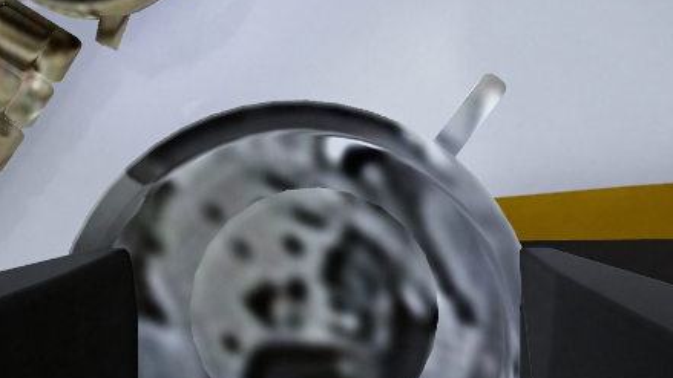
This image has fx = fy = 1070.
Input: Next, the distance between the spot at <390, 169> and the spot at <164, 309>. I need it in centimetres. Tell me briefly.
Output: Approximately 2.1 cm.
Input: distance camera the spot at <548, 204>
I need it in centimetres. Tell me briefly.
Output: Depth: 14.9 cm.
Input: How far from the camera would you say the spot at <164, 309> is in centimetres? Tell me briefly.
Output: That's 8.3 cm.
Input: Estimate the real-world distance between the spot at <548, 204> and the spot at <373, 366>. I need it in centimetres. Tell me briefly.
Output: Estimated: 7.6 cm.
